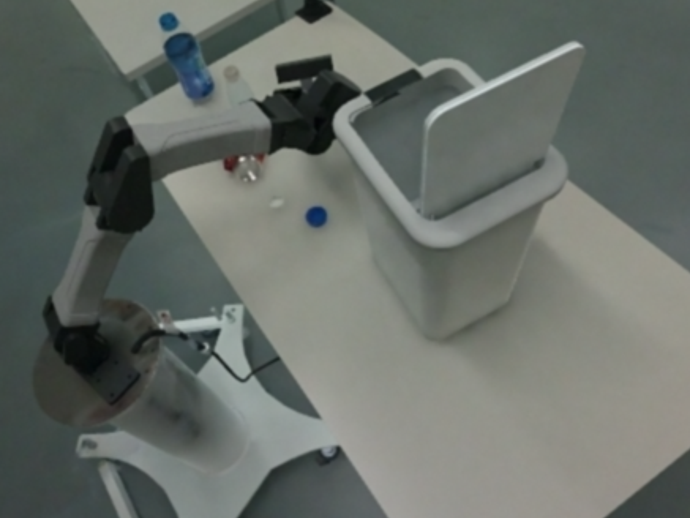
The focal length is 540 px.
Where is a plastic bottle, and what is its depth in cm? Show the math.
Pixel: (171, 38)
Edges: (164, 14), (208, 102)
Size in pixels = √((208 − 164)² + (102 − 14)²) = 98 px
Real size ≈ 20.5 cm
Depth = focal length × real size / size in pixels = 540 × 20.5 / 98 = 113.0 cm
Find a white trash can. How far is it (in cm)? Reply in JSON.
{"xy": [430, 202], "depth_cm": 57.3}
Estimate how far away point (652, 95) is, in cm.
197.1
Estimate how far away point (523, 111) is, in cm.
50.7
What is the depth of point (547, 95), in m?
0.50
